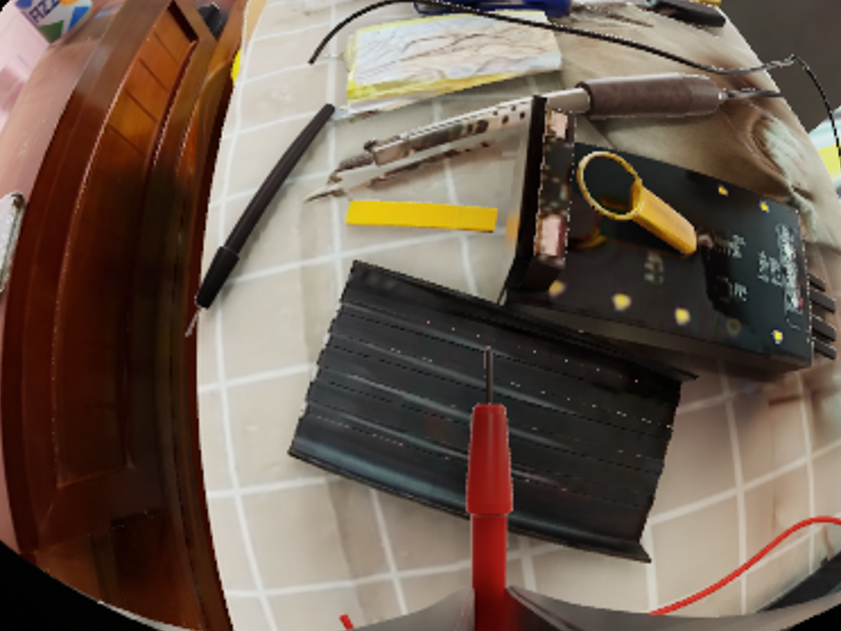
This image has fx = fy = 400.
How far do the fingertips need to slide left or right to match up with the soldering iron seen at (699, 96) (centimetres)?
10.3 right
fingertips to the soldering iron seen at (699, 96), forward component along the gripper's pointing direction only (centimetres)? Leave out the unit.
9.9
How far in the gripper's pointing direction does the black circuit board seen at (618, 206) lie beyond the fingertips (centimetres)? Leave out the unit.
6.9
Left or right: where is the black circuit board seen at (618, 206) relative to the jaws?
right
